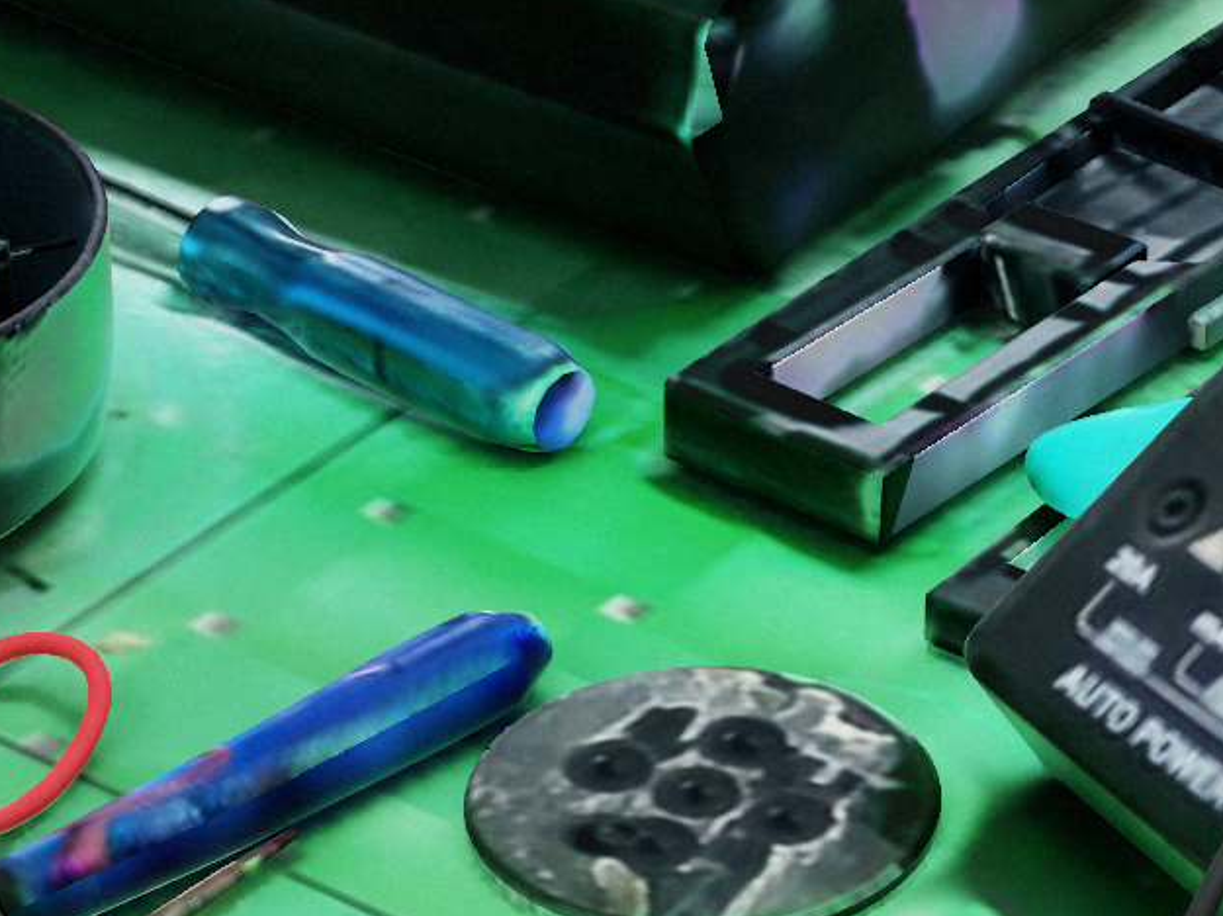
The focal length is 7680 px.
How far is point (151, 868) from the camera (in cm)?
110.3
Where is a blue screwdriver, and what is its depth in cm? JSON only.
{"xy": [173, 836], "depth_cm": 110.4}
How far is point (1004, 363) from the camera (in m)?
1.211
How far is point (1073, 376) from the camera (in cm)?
121.6
